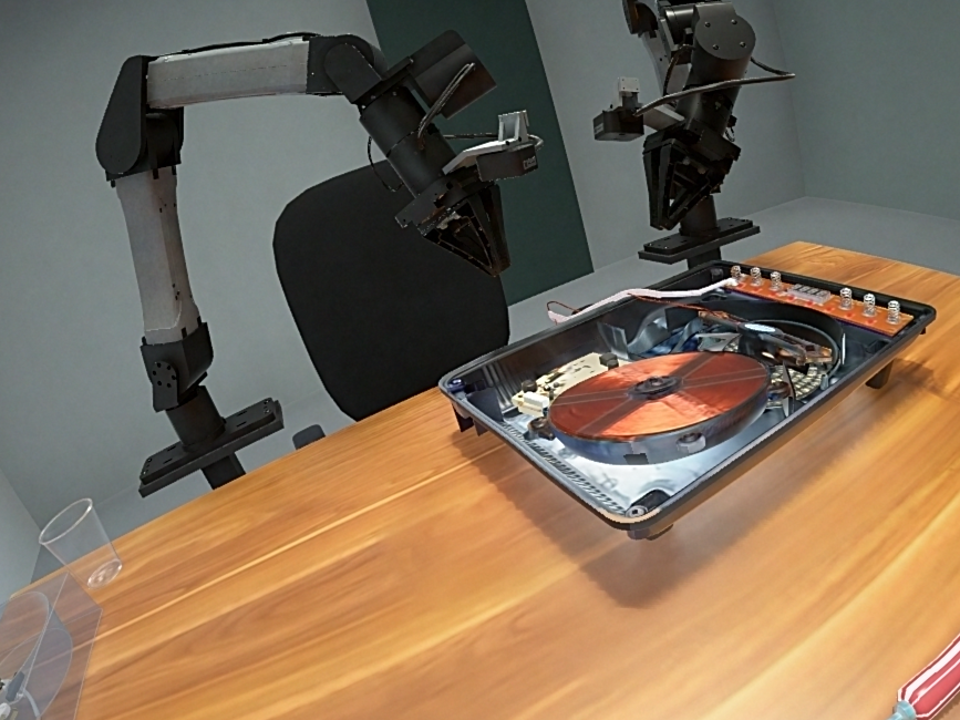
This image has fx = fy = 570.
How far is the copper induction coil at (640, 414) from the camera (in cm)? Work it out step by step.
True size ≈ 15.3 cm
Edge pixels: (545, 438), (771, 382)
Size in pixels = √((771 − 545)² + (438 − 382)²) = 233 px
Distance = focal length × true size ÷ size in pixels = 570 × 15.3 ÷ 233 = 37.4 cm
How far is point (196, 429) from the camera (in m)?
0.605
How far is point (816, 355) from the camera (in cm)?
37.3
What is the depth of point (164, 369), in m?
0.549
